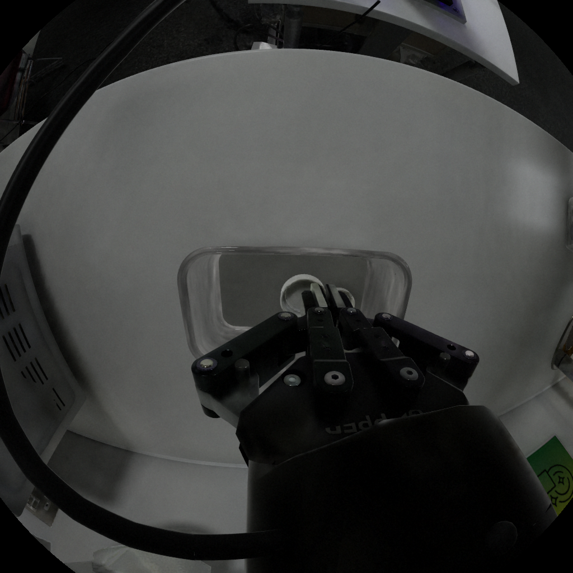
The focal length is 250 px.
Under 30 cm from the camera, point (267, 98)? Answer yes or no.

yes

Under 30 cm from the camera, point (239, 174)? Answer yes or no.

yes

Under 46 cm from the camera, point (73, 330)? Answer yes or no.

yes

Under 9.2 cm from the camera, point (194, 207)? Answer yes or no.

no

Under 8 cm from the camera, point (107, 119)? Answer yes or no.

no

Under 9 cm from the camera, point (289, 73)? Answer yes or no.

no

